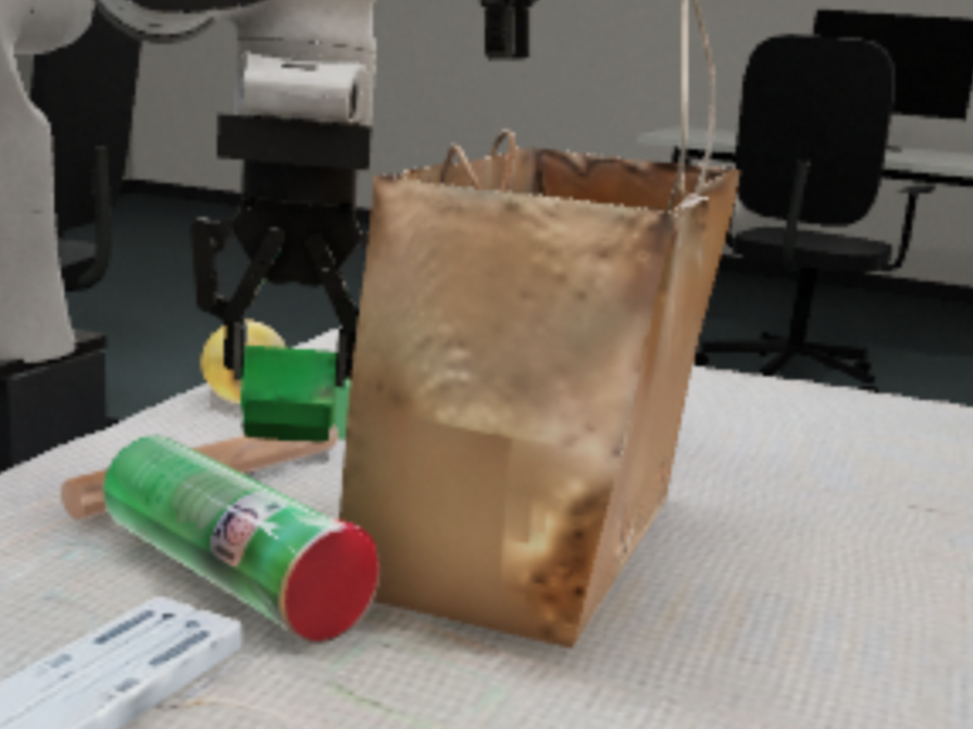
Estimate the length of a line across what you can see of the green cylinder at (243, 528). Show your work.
True span ≈ 6.6 cm
Edge pixels: (216, 583), (265, 485)
Span in the image = sqrt((265 - 216)^2 + (583 - 485)^2) = 110 px
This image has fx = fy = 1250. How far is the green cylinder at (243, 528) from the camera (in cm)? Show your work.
Depth = focal length * true span / span in the image = 1250 * 6.6 / 110 = 75.0 cm
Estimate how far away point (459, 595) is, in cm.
75.0
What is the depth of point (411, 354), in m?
0.71
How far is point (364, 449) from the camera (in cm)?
73.9
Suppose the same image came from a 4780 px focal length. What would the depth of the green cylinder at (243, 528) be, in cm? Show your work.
Depth = focal length * true span / span in the image = 4780 * 6.6 / 110 = 286.8 cm
